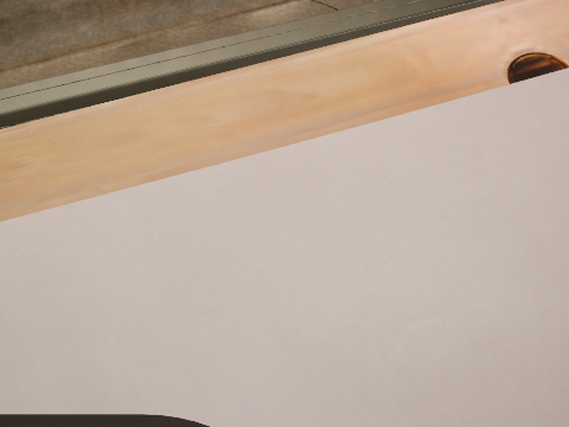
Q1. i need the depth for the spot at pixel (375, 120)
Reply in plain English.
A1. I'd say 646 mm.

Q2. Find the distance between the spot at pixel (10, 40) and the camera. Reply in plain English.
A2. I'd estimate 1584 mm.

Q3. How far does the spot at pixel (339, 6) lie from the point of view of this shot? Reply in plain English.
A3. 1642 mm or so.

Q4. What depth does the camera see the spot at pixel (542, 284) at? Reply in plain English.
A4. 546 mm.

